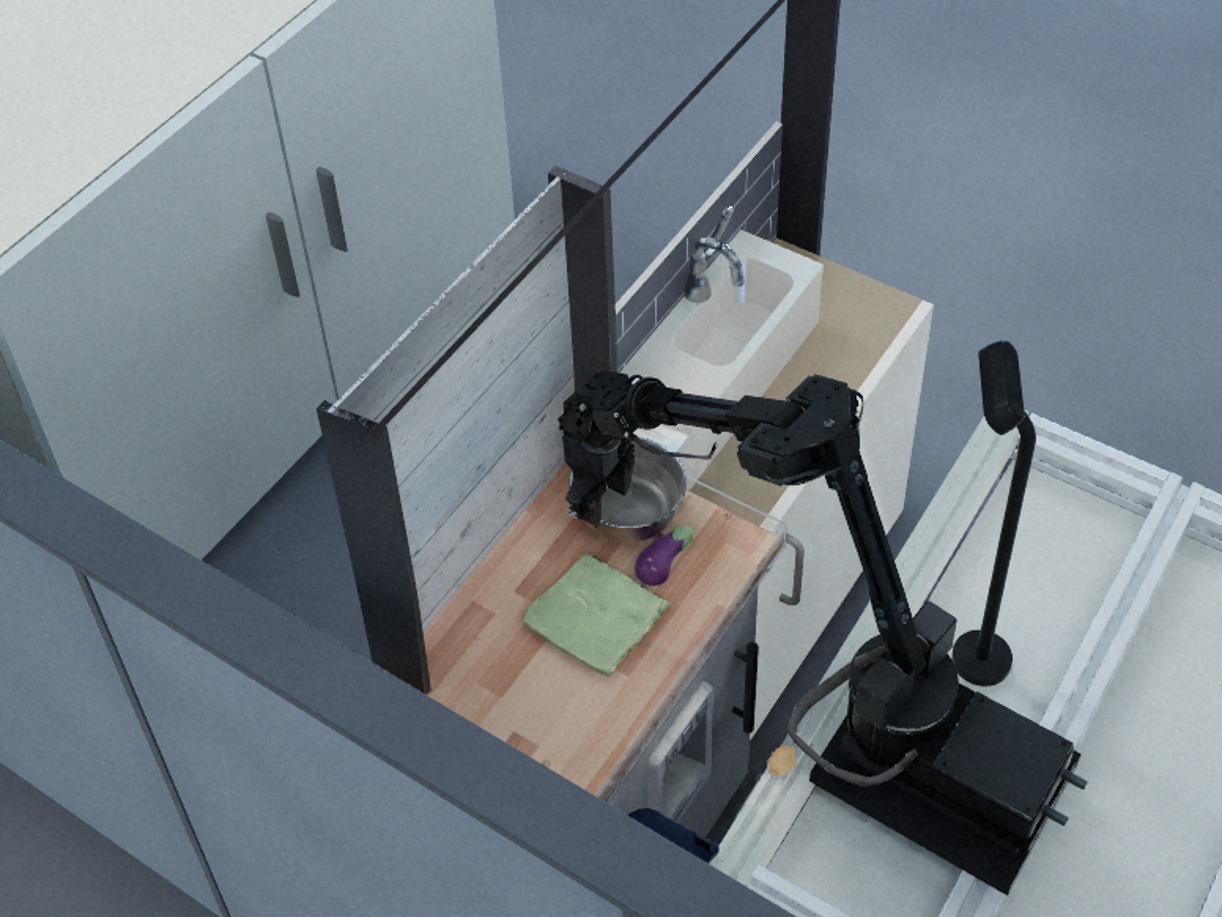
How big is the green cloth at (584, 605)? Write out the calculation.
Actual size ≈ 10.7 cm
Opposite edges: (552, 584), (637, 641)
Size in the image = √((637 − 552)² + (641 − 584)²) = 102 px
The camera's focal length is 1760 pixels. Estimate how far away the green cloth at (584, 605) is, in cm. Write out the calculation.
Depth = focal length × actual size ÷ size in the image = 1760 × 10.7 ÷ 102 = 184.6 cm
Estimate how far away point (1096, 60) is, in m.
3.144
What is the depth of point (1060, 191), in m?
2.911
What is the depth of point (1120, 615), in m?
1.755
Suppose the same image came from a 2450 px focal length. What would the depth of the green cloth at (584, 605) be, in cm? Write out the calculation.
Depth = focal length × actual size ÷ size in the image = 2450 × 10.7 ÷ 102 = 257.0 cm
